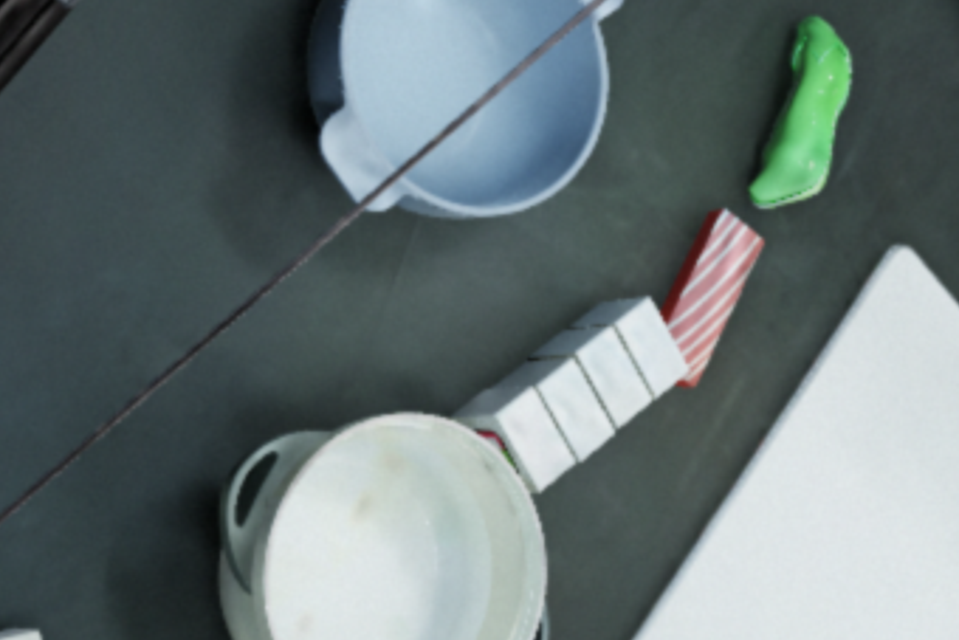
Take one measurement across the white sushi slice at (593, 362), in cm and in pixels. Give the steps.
Actual span ≈ 4.7 cm
Opposite edges: (558, 335), (647, 405)
Span in the image = √((647 − 558)² + (405 − 335)²) = 113 px
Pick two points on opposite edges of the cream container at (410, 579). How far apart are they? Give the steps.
Actual span ≈ 12.3 cm
Opposite edges: (220, 576), (546, 576)
Span in the image = 546 − 220 = 326 px
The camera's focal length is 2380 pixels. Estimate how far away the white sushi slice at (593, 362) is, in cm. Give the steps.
Depth = focal length × actual span / span in the image = 2380 × 4.7 / 113 = 99.0 cm
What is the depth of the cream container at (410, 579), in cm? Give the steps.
Depth = focal length × actual span / span in the image = 2380 × 12.3 / 326 = 89.8 cm
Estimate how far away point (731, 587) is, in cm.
102.8
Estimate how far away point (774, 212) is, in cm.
107.0
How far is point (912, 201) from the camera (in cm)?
112.1
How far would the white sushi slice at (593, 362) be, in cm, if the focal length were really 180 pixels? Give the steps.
Depth = focal length × actual span / span in the image = 180 × 4.7 / 113 = 7.5 cm
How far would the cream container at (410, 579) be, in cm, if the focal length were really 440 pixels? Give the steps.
Depth = focal length × actual span / span in the image = 440 × 12.3 / 326 = 16.6 cm
